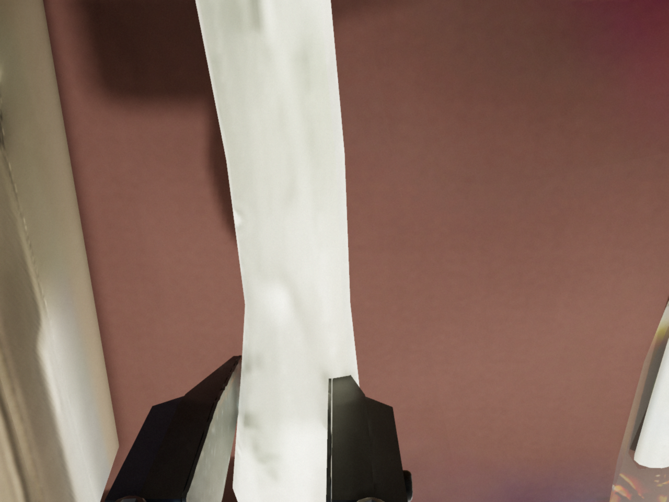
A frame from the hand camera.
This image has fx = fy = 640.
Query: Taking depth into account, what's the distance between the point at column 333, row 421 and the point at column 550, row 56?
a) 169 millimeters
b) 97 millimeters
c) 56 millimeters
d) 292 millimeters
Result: a) 169 millimeters
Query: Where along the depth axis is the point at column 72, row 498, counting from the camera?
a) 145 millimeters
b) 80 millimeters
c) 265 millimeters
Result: c) 265 millimeters
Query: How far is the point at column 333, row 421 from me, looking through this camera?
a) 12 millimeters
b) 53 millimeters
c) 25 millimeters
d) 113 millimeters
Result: d) 113 millimeters
